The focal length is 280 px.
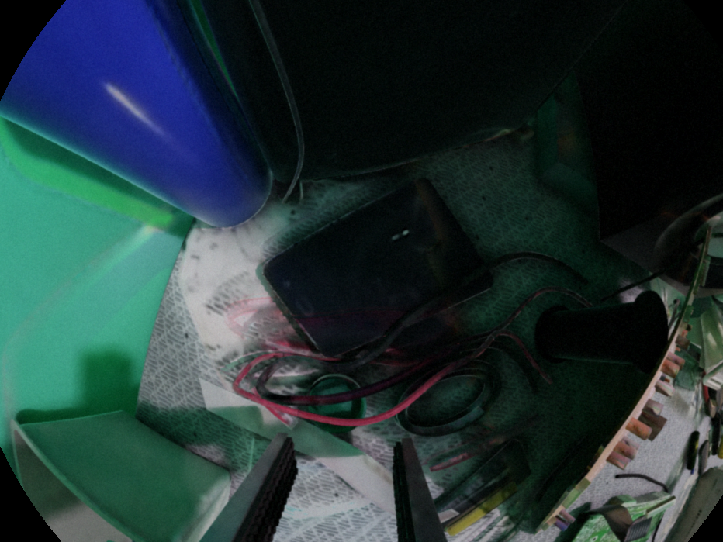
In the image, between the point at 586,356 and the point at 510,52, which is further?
the point at 586,356

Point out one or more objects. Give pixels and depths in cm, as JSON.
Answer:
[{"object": "spool", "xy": [640, 320], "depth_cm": 7.7}, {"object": "green circuit board", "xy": [586, 516], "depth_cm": 11.7}, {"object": "brown circuit board", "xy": [619, 447], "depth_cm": 7.0}]

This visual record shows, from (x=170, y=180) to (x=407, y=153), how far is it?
0.384 feet

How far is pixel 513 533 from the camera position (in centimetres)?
10.7

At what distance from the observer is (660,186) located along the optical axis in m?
0.084

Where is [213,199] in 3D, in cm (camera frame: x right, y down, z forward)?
(-6.7, -3.2, 11.4)

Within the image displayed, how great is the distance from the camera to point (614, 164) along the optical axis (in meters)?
0.123

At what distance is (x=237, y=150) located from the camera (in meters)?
0.105

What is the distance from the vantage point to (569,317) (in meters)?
0.127

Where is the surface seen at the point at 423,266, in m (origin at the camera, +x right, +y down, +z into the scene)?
(0.032, -0.002, 0.143)

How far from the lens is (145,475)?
8.2 cm

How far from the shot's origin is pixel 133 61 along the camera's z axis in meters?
0.039

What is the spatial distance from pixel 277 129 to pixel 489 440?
0.194 m

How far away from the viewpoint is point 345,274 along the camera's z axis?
14.0 centimetres

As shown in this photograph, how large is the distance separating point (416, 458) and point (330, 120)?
5.23 inches

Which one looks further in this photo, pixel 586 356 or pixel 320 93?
pixel 586 356
